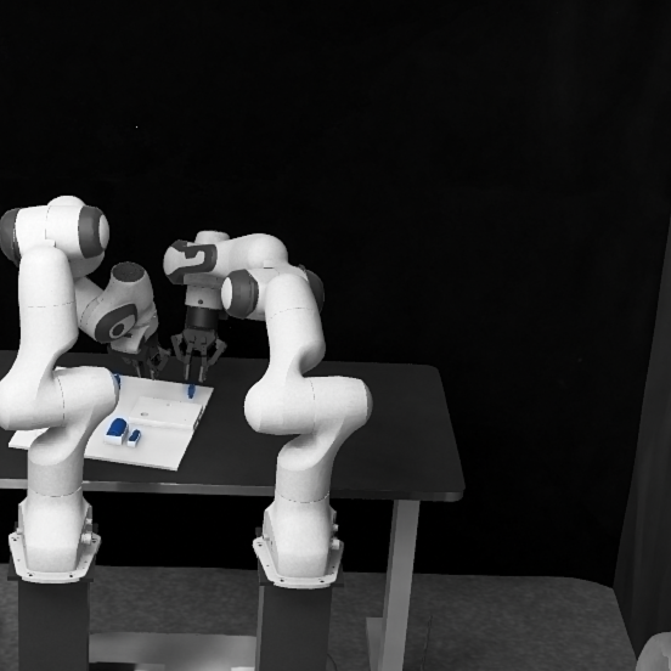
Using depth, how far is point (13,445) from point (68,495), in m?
0.47 meters.
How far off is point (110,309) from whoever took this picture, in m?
4.15 meters.
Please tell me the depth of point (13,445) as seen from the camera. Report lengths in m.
4.30 meters.
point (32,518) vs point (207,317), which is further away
Point (207,317).
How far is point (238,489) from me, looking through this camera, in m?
4.23 meters.
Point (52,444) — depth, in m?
3.85 meters.
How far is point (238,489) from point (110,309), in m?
0.48 meters.
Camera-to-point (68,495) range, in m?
3.88 meters.
